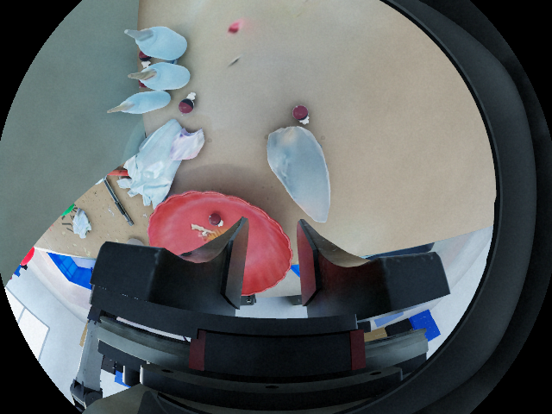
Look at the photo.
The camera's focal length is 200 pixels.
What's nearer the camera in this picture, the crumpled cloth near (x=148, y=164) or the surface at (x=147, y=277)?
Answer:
the surface at (x=147, y=277)
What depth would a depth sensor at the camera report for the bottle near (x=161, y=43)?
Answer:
12.3 centimeters
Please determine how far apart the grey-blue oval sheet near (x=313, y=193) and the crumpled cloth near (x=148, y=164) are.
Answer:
21.2 centimeters
